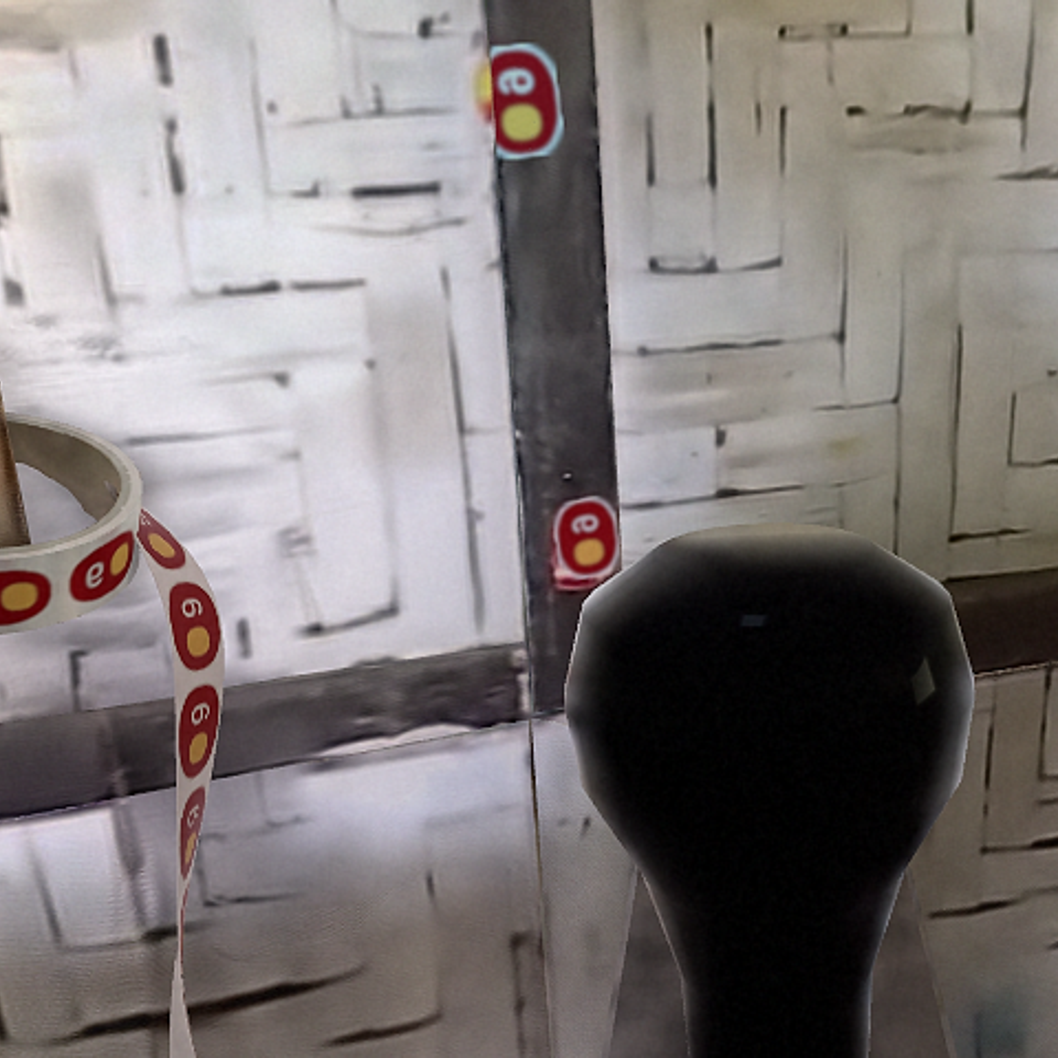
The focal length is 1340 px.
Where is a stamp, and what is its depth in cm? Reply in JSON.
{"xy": [752, 739], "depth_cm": 10.0}
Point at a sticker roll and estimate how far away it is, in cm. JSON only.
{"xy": [73, 578], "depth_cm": 45.8}
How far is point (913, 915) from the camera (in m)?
0.171
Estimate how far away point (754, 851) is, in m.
0.103
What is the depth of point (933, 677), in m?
0.105
